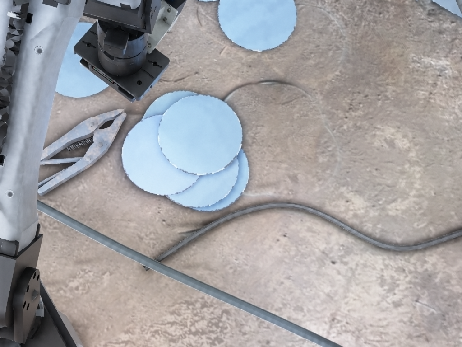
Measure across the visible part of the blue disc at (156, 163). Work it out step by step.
Physical span ≈ 11.4 cm
Edge pixels: (134, 126), (175, 194)
Span in the image = √((175 − 134)² + (194 − 126)²) = 79 px
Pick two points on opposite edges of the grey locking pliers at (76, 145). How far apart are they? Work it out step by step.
Physical span ≈ 5.6 cm
Edge pixels: (67, 132), (91, 165)
Span in the image = √((91 − 67)² + (165 − 132)²) = 41 px
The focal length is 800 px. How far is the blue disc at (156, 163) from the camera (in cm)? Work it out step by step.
Distance = focal length × physical span ÷ span in the image = 800 × 11.4 ÷ 79 = 115.4 cm
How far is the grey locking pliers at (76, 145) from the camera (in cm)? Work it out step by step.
Distance = focal length × physical span ÷ span in the image = 800 × 5.6 ÷ 41 = 109.3 cm
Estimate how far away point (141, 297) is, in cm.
105.9
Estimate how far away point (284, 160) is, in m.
1.120
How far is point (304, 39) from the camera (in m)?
1.172
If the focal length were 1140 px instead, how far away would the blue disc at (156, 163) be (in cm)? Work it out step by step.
Distance = focal length × physical span ÷ span in the image = 1140 × 11.4 ÷ 79 = 164.5 cm
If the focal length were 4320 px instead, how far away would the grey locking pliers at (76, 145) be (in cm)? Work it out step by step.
Distance = focal length × physical span ÷ span in the image = 4320 × 5.6 ÷ 41 = 590.0 cm
